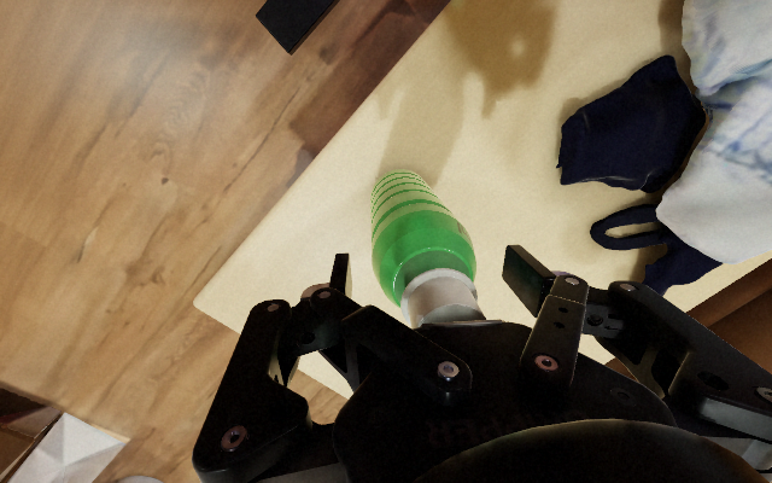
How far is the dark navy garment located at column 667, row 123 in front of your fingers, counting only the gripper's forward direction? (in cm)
10.1 cm
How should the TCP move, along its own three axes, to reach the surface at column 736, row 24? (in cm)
right by 21.7 cm, then up by 13.2 cm, then forward by 6.7 cm
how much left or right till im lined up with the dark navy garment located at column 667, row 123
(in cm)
right by 22.9 cm
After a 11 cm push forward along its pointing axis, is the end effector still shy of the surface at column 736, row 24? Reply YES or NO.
NO
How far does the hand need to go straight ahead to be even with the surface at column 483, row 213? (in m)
0.147 m
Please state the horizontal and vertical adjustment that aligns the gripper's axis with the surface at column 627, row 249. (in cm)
right by 27.2 cm, then down by 6.8 cm
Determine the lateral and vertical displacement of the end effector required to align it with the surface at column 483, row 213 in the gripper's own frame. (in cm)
right by 9.5 cm, then down by 2.3 cm
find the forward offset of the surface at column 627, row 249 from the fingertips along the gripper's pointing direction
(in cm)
13.6 cm
